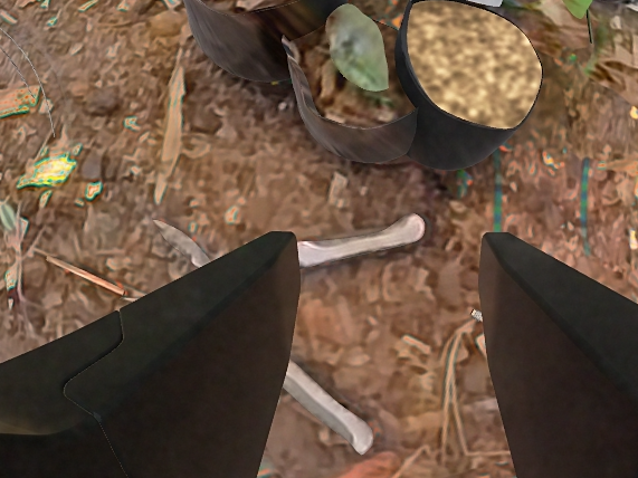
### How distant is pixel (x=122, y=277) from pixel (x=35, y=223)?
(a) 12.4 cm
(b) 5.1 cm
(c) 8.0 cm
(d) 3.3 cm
(c)

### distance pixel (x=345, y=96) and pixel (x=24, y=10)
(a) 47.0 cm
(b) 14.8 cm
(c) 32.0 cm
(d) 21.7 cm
(c)

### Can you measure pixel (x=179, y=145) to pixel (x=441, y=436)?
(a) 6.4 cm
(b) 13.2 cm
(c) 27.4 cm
(c)

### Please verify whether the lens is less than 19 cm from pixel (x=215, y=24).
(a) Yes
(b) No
(b)

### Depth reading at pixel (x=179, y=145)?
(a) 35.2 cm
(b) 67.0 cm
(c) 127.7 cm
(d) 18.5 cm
(a)

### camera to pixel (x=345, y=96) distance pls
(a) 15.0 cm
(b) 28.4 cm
(b)

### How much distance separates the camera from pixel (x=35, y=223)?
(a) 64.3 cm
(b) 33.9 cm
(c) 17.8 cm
(b)

